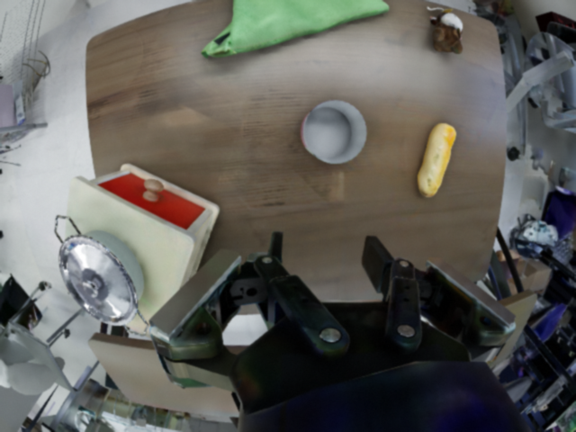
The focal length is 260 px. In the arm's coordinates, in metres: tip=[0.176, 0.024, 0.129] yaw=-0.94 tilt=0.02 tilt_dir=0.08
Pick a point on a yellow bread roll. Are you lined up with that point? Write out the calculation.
Yellow bread roll: at (428, 180)
Where the gripper would land: (304, 194)
Offset right in the image ≈ 0.155 m
Offset up in the image ≈ 0.036 m
Image right, in the arm's axes = (cos(yaw), sin(yaw)) = (cos(-0.94), sin(-0.94)) = (0.590, -0.808)
Image up, in the arm's axes = (-sin(yaw), cos(yaw)) = (0.808, 0.590)
Move = offset right × image right + offset up × image up = 0.155 × (0.590, -0.808) + 0.036 × (0.808, 0.590) = (0.121, -0.104) m
Goal = tip + move = (0.176, 0.024) + (0.121, -0.104) = (0.297, -0.080) m
Length of the move = √(0.121² + (-0.104)²) = 0.160 m
Lined up (within 0.02 m)? 0.160 ≥ 0.02, so no
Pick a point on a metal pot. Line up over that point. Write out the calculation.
Metal pot: at (116, 245)
Where the gripper would land: (304, 194)
Offset right in the image ≈ -0.175 m
Offset up in the image ≈ -0.024 m
Image right, in the arm's axes = (cos(yaw), sin(yaw)) = (cos(-0.94), sin(-0.94)) = (0.590, -0.808)
Image up, in the arm's axes = (-sin(yaw), cos(yaw)) = (0.808, 0.590)
Move = offset right × image right + offset up × image up = -0.175 × (0.590, -0.808) + (-0.024) × (0.808, 0.590) = (-0.123, 0.127) m
Goal = tip + move = (0.176, 0.024) + (-0.123, 0.127) = (0.053, 0.151) m
Length of the move = √((-0.123)² + 0.127²) = 0.177 m
Lined up before moving (within 0.02 m)? 0.177 ≥ 0.02, so no
